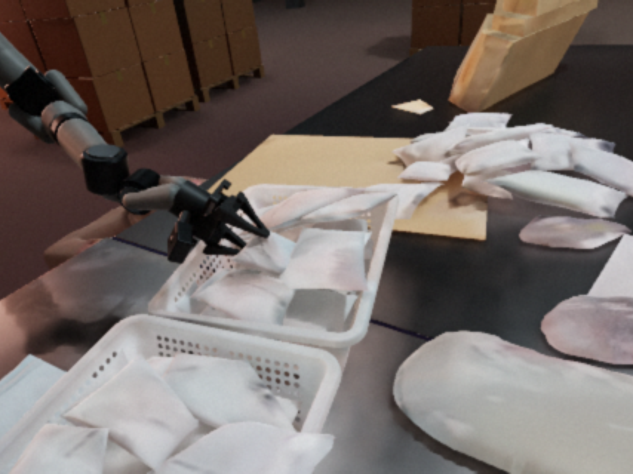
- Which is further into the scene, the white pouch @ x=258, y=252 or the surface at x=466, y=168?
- the surface at x=466, y=168
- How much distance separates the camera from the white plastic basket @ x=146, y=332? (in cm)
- 60.8 cm
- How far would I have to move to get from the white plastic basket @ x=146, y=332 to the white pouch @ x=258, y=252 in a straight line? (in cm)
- 18.7 cm
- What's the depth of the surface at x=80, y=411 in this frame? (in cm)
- 46.2 cm
